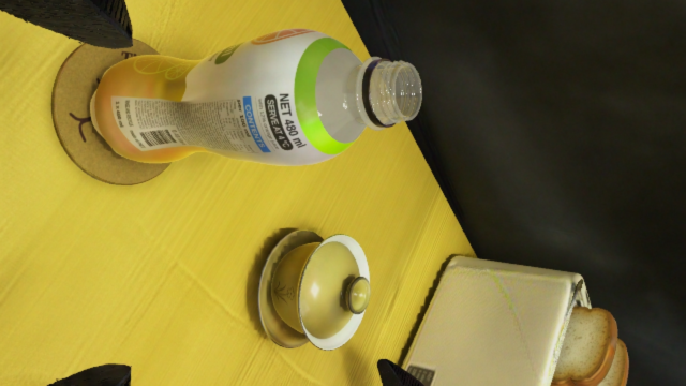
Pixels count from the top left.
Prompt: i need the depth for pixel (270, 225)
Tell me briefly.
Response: 19.9 inches from the camera.

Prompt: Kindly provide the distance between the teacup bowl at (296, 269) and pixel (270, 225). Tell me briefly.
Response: Roughly 2.2 inches.

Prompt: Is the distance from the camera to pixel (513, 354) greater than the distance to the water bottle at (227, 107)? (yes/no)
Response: Yes

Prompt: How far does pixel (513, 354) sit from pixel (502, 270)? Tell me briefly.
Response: Close to 4.5 inches.

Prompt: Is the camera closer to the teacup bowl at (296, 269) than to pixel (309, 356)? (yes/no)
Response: Yes

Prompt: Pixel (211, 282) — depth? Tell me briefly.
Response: Around 18.0 inches.

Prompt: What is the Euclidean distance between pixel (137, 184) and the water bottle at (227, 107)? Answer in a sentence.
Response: I'd say 5.8 inches.

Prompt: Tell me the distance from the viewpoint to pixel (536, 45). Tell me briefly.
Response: 21.9 inches from the camera.

